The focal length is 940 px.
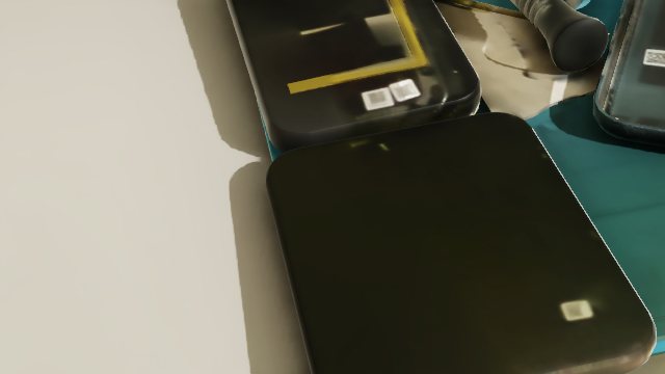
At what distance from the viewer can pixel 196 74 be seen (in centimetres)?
30.3

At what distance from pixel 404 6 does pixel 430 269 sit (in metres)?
0.109

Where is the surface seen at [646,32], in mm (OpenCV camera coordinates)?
(99, -49, 295)

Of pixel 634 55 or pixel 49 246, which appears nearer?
pixel 49 246

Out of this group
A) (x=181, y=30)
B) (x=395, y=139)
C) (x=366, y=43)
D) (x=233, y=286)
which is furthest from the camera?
(x=181, y=30)

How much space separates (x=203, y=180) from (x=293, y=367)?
7.1 centimetres

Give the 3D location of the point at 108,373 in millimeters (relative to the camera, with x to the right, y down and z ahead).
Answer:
(-52, 43, 217)

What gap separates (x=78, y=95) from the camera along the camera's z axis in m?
0.298

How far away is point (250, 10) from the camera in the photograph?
11.83 inches

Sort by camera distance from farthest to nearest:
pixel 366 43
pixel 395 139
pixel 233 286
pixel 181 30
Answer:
1. pixel 181 30
2. pixel 366 43
3. pixel 395 139
4. pixel 233 286

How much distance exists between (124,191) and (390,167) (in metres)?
0.075

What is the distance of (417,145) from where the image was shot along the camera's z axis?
0.834 ft

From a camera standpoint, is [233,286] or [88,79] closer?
[233,286]

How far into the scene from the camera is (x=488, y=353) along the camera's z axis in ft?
0.652

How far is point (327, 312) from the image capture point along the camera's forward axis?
0.211 metres

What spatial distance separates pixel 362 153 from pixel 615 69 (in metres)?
0.086

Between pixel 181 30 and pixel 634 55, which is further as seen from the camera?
pixel 181 30

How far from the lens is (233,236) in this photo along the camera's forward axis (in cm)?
24.8

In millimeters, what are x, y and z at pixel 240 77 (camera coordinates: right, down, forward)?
(-29, -35, 300)

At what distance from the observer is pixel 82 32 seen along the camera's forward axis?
32.5cm

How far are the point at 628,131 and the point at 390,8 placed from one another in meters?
0.085

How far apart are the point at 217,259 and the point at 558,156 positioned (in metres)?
0.097

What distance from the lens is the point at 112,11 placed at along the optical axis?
334 mm
